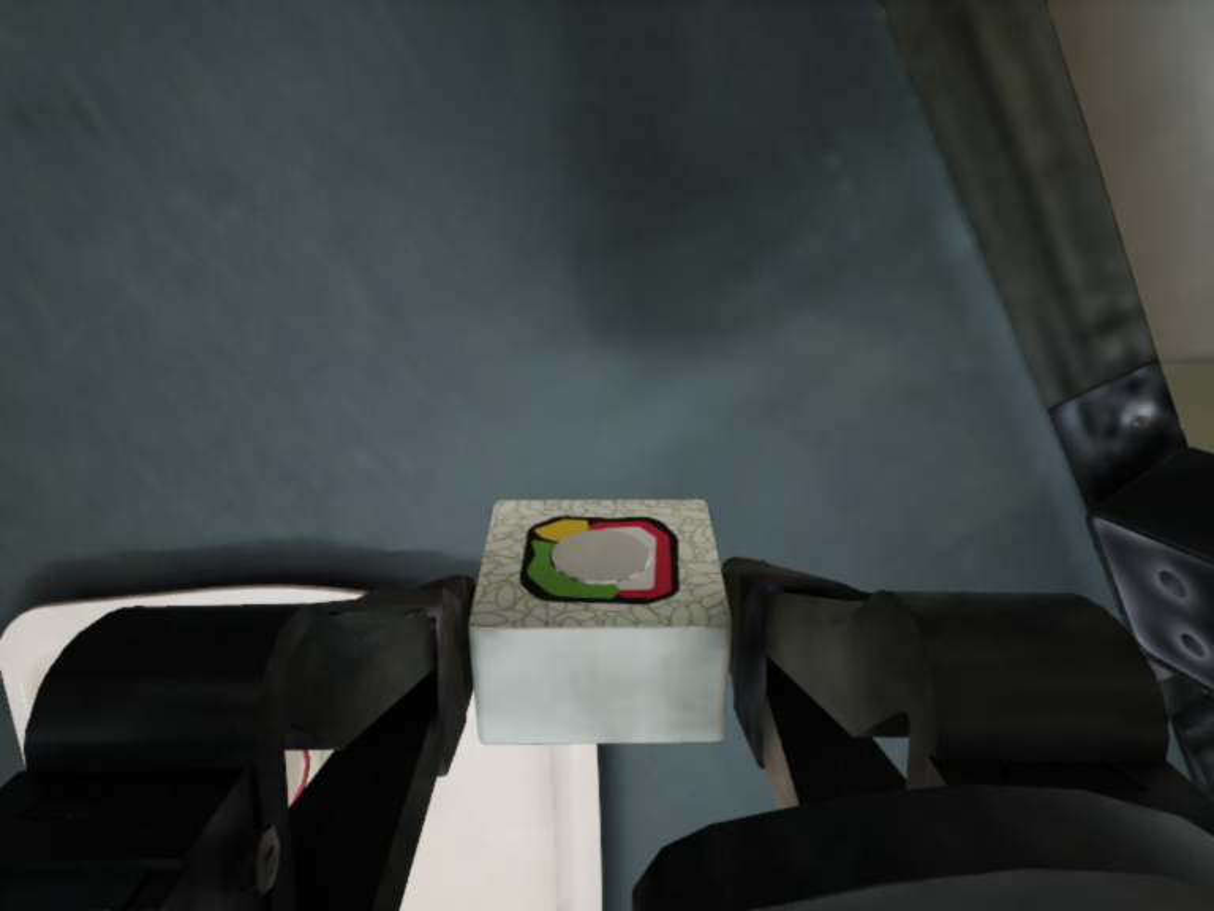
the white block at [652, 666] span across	3.7 centimetres
